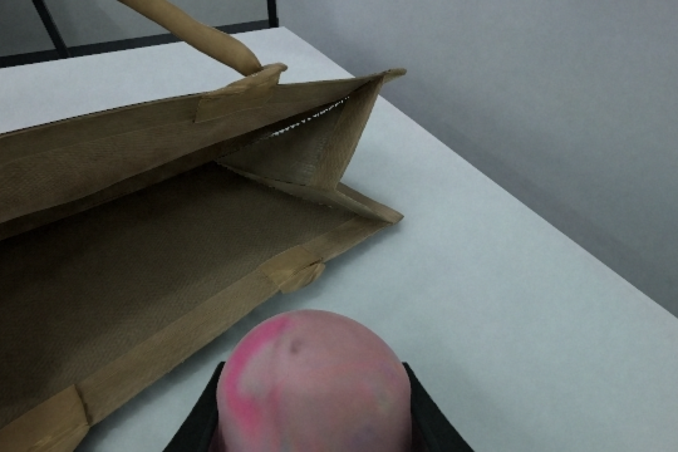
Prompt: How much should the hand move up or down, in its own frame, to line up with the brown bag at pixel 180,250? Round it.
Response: It's 2 centimetres down in the gripper's frame.

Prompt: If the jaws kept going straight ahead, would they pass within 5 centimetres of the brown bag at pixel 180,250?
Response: No.

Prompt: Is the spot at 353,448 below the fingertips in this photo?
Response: Yes.

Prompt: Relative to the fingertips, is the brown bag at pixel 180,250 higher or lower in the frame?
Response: In the frame, the brown bag at pixel 180,250 appears higher than the fingertips.

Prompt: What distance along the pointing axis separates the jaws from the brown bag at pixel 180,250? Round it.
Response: 14 centimetres along the approach axis.

